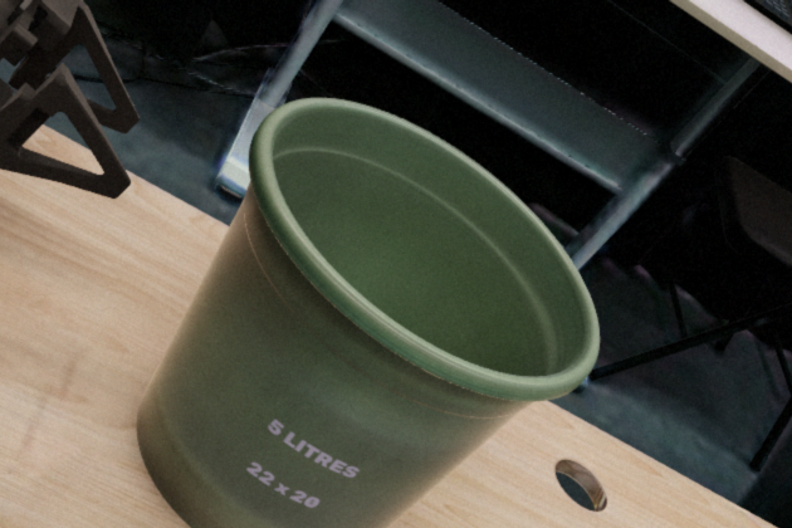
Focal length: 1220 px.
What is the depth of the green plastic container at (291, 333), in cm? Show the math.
Real size ≈ 17.9 cm
Edges: (198, 287), (510, 419)
Apparent size = √((510 − 198)² + (419 − 287)²) = 339 px
Depth = focal length × real size / apparent size = 1220 × 17.9 / 339 = 64.4 cm
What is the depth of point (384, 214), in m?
0.749
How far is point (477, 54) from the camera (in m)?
2.419
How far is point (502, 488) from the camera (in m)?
0.877
